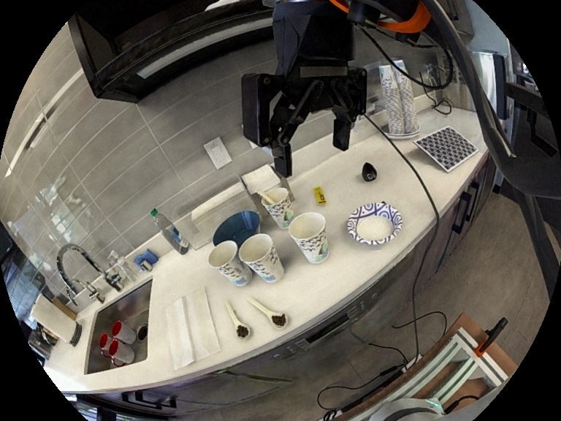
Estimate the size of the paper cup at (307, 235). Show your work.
True size ≈ 13.0 cm
Edges: (305, 212), (310, 262)
Size in the image = √((310 − 305)² + (262 − 212)²) = 50 px
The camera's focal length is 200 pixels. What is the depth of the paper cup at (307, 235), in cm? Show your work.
Distance from the camera = focal length × true size / size in the image = 200 × 13.0 / 50 = 52.0 cm
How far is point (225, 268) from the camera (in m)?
0.453
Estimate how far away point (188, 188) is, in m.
0.742
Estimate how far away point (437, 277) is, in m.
0.981
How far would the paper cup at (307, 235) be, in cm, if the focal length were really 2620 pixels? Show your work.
Distance from the camera = focal length × true size / size in the image = 2620 × 13.0 / 50 = 681.2 cm
